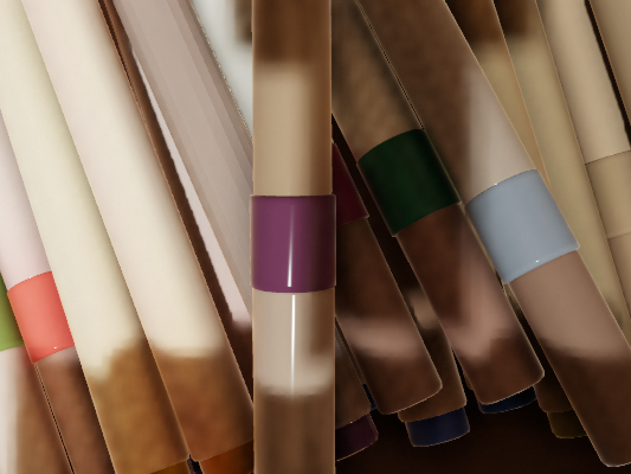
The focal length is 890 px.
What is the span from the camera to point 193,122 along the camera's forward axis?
0.124 m

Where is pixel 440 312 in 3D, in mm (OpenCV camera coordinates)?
(17, 10, 121)

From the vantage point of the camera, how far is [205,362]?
0.119m

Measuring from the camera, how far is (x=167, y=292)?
0.120 metres

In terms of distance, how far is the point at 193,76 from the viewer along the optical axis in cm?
12.5

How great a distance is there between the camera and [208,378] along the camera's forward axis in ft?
0.390

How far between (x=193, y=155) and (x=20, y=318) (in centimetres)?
3.6

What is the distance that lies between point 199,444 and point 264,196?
3.6 cm

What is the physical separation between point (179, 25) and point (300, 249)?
41 mm

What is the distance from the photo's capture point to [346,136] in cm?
12.6

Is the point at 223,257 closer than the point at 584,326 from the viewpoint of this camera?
No

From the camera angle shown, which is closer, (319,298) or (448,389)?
(319,298)

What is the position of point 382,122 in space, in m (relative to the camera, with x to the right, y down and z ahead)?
(0.009, -0.016, 0.122)

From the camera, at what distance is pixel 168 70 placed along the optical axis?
0.125 m

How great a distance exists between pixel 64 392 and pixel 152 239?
28 millimetres

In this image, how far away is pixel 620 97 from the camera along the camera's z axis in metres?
0.133

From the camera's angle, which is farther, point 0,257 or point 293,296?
point 0,257
